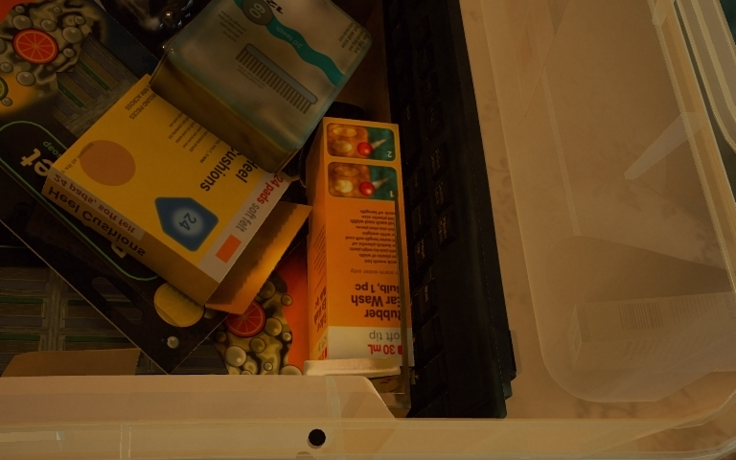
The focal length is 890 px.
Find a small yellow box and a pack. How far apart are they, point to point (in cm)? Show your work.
Small yellow box: pixel (157, 181), depth ~ 41.3 cm
Pack: pixel (255, 51), depth ~ 44.5 cm
Difference across the image ~ 7.9 cm
Depth difference = 44.5 - 41.3 = 3.2 cm
Total distance = sqrt(difference across the image**2 + depth difference**2) = sqrt(7.9**2 + 3.2**2) = 8.5 cm
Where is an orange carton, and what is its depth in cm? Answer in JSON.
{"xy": [357, 273], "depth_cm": 42.1}
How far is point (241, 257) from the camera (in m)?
0.437
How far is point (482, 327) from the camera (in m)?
0.390
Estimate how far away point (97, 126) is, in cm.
41.3
